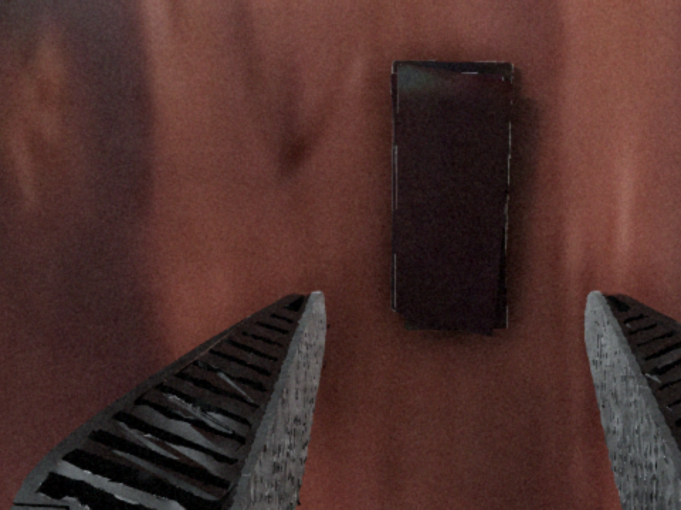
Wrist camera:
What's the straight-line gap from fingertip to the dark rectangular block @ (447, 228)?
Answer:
Approximately 2.5 centimetres
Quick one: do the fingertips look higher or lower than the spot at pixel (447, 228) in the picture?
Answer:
Lower
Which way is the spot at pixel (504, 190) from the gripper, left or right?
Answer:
Right
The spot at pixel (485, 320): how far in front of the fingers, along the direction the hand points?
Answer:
Approximately 1.6 centimetres
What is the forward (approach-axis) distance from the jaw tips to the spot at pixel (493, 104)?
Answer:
Approximately 3.6 centimetres
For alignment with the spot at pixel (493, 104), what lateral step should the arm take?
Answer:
Right 0.8 centimetres
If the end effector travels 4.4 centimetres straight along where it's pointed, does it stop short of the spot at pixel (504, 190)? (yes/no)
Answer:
No
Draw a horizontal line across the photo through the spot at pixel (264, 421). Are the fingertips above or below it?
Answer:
Above
